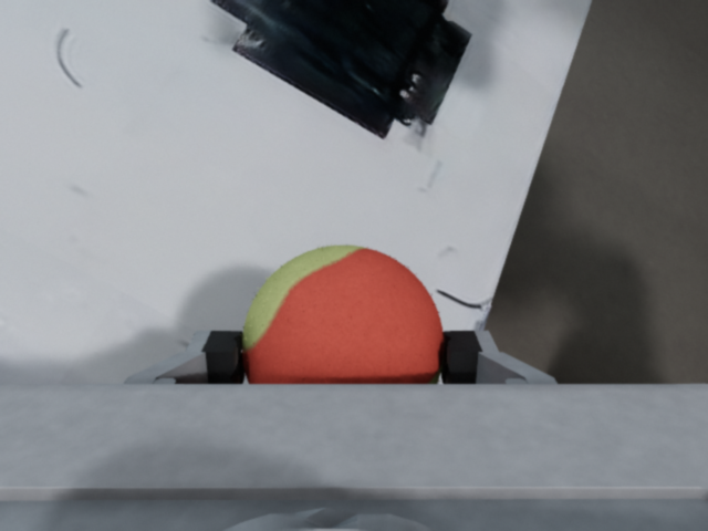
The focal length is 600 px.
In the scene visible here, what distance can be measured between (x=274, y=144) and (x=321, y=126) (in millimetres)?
31

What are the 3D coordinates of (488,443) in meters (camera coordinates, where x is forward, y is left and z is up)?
(0.125, -0.028, -0.037)

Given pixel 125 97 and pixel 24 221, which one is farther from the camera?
pixel 125 97

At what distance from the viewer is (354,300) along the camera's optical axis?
173 mm

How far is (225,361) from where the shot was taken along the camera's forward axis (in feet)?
0.59

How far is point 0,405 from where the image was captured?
0.14m

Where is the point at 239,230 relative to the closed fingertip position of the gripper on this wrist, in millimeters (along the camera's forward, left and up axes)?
(102, 54, 45)

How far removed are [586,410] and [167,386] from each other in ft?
0.32

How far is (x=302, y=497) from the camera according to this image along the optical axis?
113 millimetres

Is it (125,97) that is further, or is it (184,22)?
(184,22)

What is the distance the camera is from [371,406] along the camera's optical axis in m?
0.14

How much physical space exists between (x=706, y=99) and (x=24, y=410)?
2.08 metres

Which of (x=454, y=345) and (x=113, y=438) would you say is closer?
(x=113, y=438)

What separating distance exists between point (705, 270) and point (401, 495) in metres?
1.67

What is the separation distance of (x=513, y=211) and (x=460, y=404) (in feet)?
0.83

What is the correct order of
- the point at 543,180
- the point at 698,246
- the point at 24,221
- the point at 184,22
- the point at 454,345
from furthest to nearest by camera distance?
the point at 698,246
the point at 543,180
the point at 184,22
the point at 24,221
the point at 454,345

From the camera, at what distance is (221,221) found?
30.0cm

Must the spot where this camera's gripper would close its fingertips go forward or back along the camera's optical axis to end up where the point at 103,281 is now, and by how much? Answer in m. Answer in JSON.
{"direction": "forward", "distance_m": 0.070}

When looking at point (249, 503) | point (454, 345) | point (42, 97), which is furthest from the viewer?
point (42, 97)

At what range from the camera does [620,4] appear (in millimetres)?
1823

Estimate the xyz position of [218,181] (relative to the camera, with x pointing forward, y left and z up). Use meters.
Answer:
(0.307, 0.069, 0.043)

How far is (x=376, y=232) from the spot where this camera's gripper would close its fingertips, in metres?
0.14

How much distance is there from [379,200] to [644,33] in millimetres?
1831

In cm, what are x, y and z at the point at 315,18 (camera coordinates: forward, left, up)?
(36.9, 2.3, 15.2)

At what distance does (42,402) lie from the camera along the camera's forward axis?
0.453 ft

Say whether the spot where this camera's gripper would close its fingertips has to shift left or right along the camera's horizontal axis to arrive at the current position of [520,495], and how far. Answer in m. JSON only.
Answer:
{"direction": "right", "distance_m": 0.035}

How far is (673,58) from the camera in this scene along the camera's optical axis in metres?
1.82
